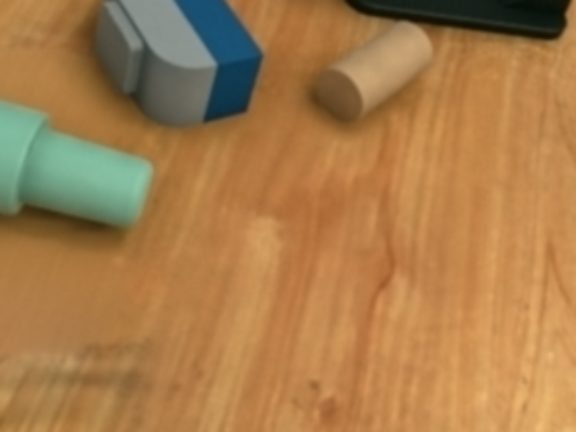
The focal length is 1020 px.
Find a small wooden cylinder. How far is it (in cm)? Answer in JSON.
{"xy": [377, 75], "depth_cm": 40.3}
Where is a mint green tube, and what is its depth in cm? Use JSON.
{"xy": [13, 142], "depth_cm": 31.1}
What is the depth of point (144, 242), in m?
0.339
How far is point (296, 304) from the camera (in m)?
0.341
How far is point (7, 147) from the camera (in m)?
0.310
